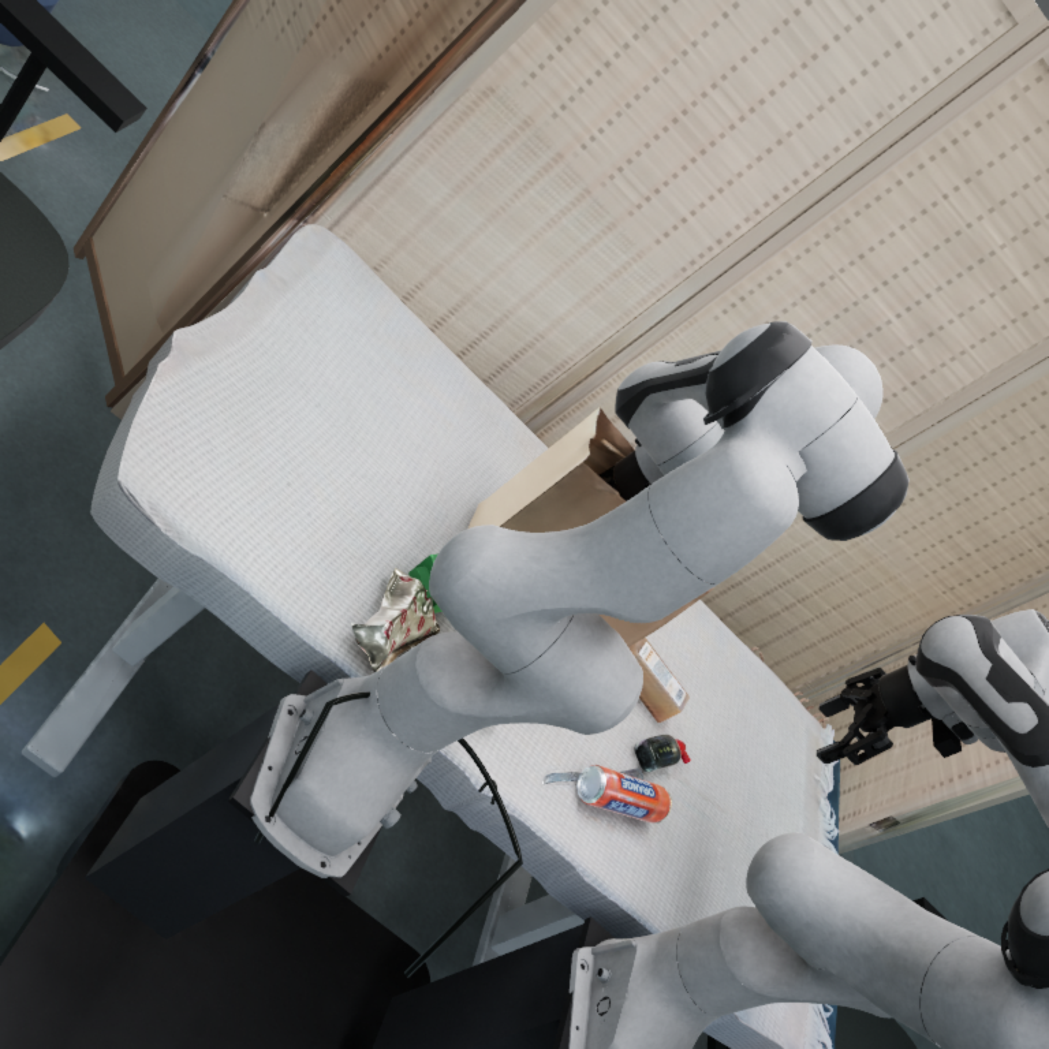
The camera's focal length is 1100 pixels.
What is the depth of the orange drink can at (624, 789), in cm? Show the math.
True size: about 5.6 cm
Edges: (618, 813), (629, 775)
Size in the image = sqrt((629 - 618)^2 + (813 - 775)^2) = 40 px
Distance = focal length * true size / size in the image = 1100 * 5.6 / 40 = 154.0 cm
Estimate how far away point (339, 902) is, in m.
1.87
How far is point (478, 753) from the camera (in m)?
1.45
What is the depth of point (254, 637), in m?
1.35
